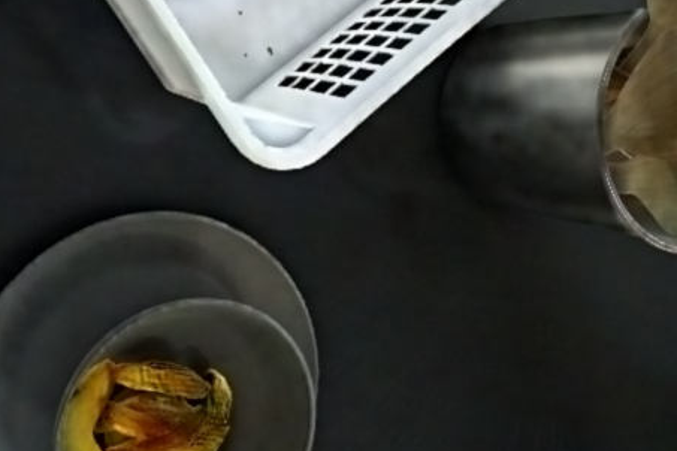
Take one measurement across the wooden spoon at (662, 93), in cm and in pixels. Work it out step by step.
True size ~ 6.0 cm
Edges: (656, 158), (668, 29)
Size in pixels = sqrt((668 - 656)**2 + (158 - 29)**2) = 130 px
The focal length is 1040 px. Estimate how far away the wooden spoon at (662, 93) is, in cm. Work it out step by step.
Depth = focal length * true size / size in pixels = 1040 * 6.0 / 130 = 48.0 cm
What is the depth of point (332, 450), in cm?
64.3
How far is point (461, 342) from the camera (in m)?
0.691
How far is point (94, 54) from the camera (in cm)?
56.5
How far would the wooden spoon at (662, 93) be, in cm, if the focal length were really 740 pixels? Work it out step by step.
Depth = focal length * true size / size in pixels = 740 * 6.0 / 130 = 34.2 cm
